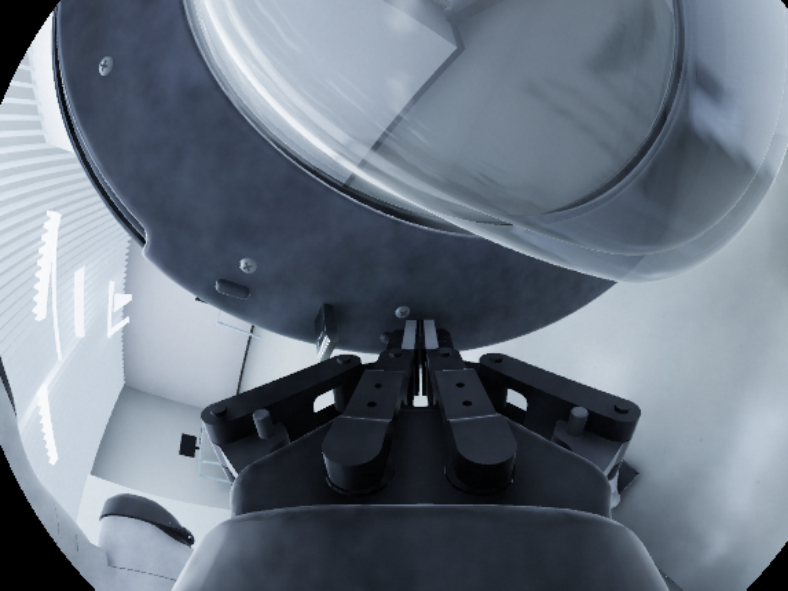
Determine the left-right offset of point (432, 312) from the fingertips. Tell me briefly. Close to 0.6 cm right.
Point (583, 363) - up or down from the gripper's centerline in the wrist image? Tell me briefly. Shift down, then it points at point (583, 363).
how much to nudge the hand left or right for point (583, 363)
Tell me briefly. Looks like 28.3 cm right.
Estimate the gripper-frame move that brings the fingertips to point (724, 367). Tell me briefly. Move 42.1 cm right, 11.8 cm down and 10.2 cm forward.
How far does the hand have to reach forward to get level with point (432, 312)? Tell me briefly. Around 1.2 cm to go.
